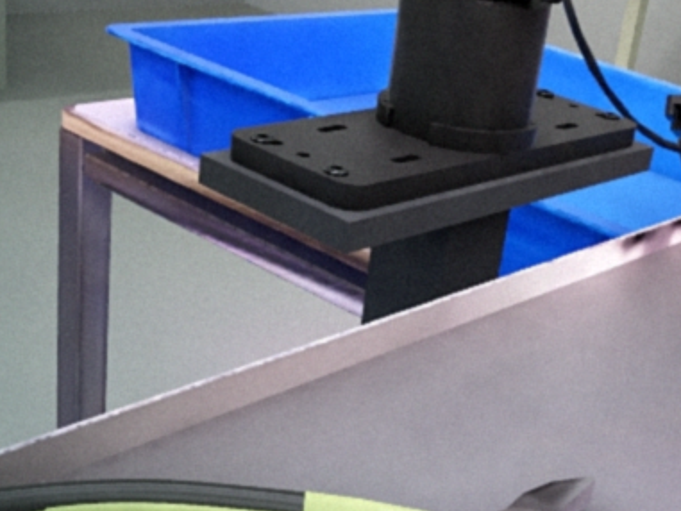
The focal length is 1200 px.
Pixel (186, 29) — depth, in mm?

965 millimetres

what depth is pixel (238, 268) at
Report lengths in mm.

2485 millimetres

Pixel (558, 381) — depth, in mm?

359 millimetres

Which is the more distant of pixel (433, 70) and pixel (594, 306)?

Pixel (433, 70)

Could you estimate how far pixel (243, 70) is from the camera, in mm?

1016 millimetres

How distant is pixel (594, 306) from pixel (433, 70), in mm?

124 millimetres

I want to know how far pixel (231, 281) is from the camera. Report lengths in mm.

2423 millimetres

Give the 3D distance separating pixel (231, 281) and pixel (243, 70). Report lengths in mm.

1428 millimetres

